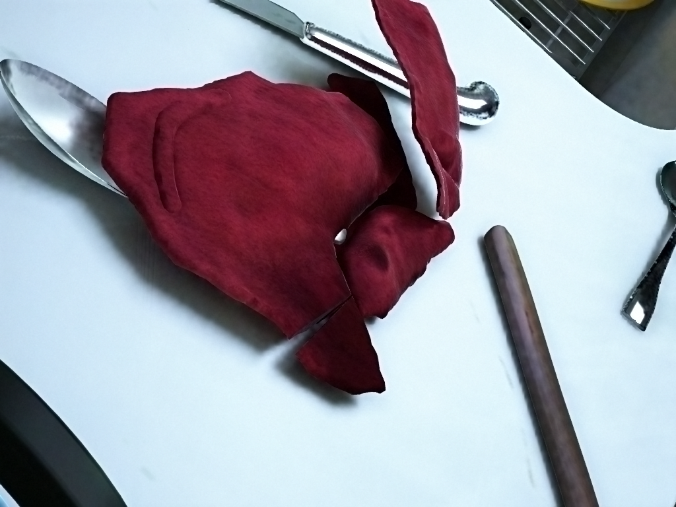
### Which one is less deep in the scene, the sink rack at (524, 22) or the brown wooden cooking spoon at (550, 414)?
The brown wooden cooking spoon.

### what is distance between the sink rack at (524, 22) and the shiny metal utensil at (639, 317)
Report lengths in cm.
62 cm.

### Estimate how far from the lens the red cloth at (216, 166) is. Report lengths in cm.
99 cm.

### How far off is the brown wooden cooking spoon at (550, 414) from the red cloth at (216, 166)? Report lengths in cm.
20 cm.

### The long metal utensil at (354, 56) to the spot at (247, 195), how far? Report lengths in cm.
18 cm.

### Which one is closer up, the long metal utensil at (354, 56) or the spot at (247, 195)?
The spot at (247, 195).

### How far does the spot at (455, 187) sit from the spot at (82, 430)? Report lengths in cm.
27 cm.

